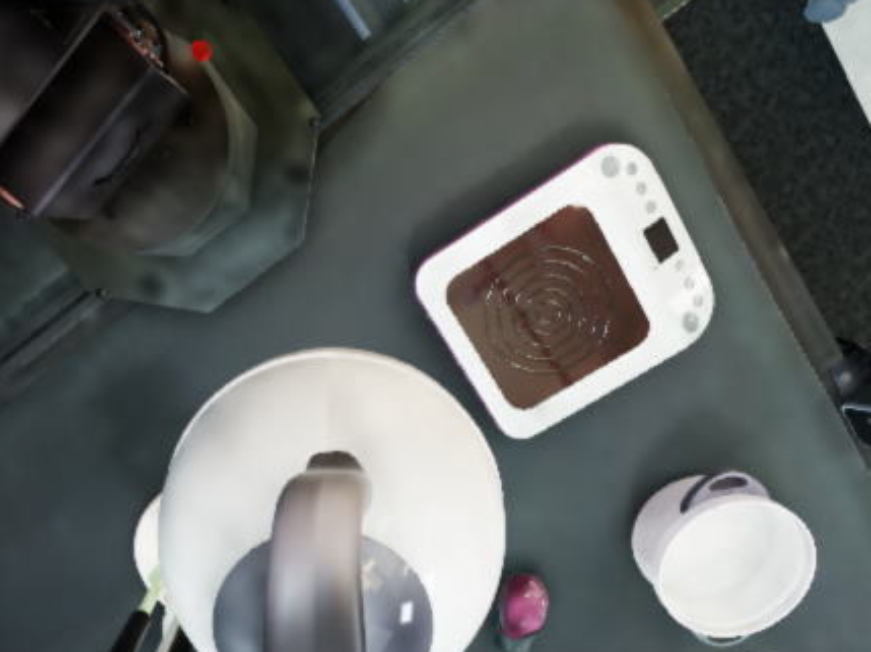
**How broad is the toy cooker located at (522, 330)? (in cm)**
Around 18.3 centimetres, I'd say.

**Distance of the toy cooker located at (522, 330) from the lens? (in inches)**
Its depth is about 15.6 inches.

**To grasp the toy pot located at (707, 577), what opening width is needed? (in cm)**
Maybe 11.3 centimetres.

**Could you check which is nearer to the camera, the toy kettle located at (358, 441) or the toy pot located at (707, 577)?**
The closer one is the toy kettle.

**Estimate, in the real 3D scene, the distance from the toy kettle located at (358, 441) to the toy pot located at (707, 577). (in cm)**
Best guess: 46.6 centimetres.

